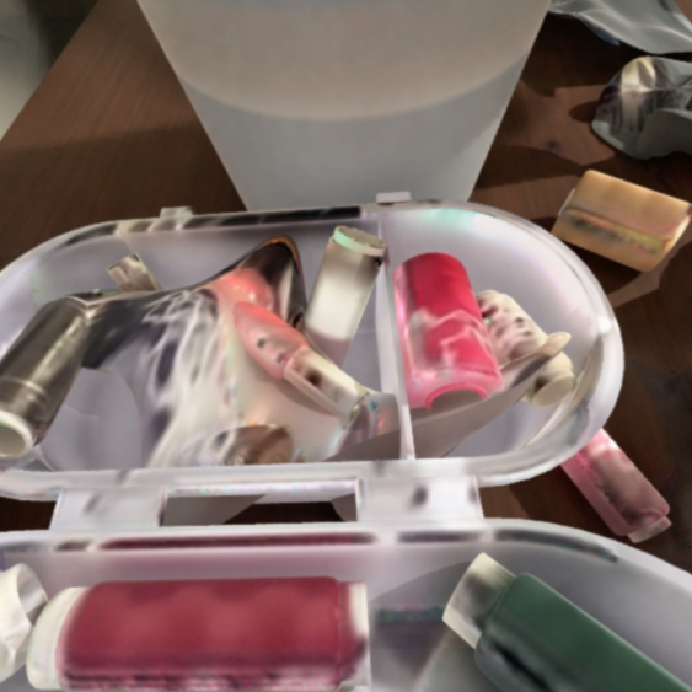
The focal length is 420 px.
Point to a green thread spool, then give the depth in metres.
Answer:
(622, 691), 0.065 metres

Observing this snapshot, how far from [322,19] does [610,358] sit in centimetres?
11.9

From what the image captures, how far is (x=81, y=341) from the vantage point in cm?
13.1

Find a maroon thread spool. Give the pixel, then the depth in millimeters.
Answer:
(189,652), 75 millimeters

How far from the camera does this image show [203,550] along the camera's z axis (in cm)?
9.1

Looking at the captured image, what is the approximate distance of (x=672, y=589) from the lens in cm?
8.1

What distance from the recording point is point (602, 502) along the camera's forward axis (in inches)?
5.81

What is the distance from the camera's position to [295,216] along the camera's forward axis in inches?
5.73

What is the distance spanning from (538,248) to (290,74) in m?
0.095

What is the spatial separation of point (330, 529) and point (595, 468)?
0.104 m

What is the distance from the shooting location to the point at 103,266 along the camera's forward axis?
15.6 cm

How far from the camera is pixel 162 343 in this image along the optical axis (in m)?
0.123

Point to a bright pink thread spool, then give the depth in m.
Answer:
[432, 306], 0.119 m

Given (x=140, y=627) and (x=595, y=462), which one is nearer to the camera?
(x=140, y=627)

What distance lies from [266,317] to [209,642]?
8.4 centimetres

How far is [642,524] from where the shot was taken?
14.0cm

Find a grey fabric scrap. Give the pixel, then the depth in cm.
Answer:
[629,4], 31.4 cm

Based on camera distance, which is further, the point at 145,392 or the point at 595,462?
the point at 595,462

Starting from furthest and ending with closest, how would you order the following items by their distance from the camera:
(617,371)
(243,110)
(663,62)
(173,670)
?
(663,62), (243,110), (617,371), (173,670)

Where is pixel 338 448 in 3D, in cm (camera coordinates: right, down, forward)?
(-0.2, 2.8, 11.8)

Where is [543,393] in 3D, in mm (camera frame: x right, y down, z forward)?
(58, 14, 127)
